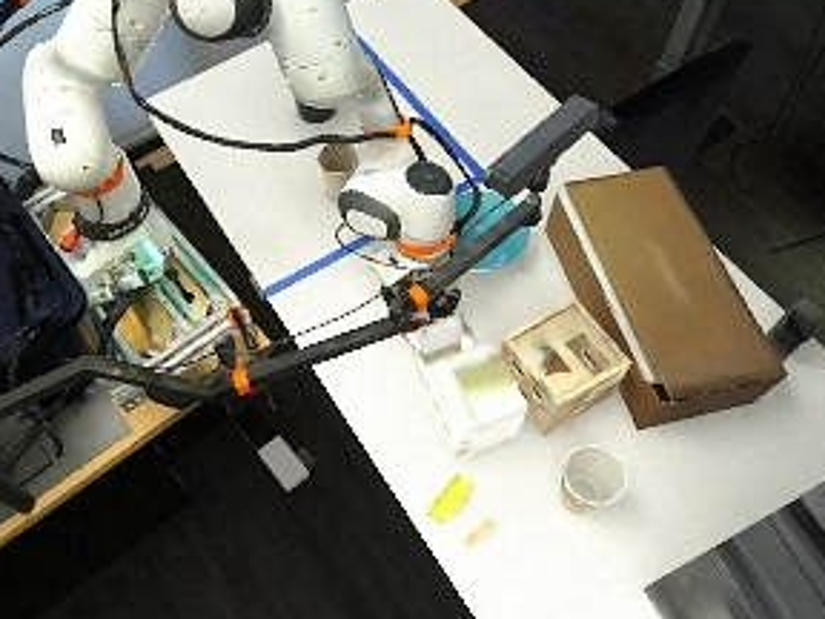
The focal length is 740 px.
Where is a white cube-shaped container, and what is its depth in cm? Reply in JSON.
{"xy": [454, 359], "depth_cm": 118.9}
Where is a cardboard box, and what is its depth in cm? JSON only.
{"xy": [666, 310], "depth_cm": 118.1}
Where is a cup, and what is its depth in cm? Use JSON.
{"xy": [600, 465], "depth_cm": 115.1}
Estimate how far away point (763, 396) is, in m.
1.243
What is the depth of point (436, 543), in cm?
118.4
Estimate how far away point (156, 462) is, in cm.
189.5
